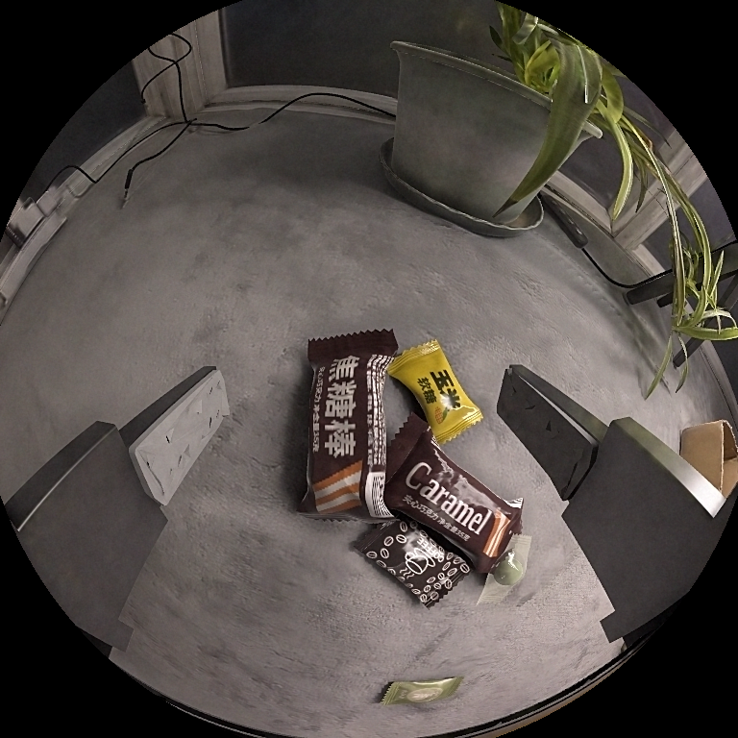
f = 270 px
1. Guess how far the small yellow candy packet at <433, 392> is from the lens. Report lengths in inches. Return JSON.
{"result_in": 4.7}
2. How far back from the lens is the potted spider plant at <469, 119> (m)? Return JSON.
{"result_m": 0.097}
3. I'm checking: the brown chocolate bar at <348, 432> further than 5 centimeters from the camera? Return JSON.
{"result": true}
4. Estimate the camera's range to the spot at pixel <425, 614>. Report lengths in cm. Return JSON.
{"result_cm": 9.4}
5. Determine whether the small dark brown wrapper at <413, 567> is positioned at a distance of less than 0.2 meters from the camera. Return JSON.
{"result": true}
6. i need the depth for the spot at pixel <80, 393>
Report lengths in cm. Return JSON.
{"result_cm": 10.3}
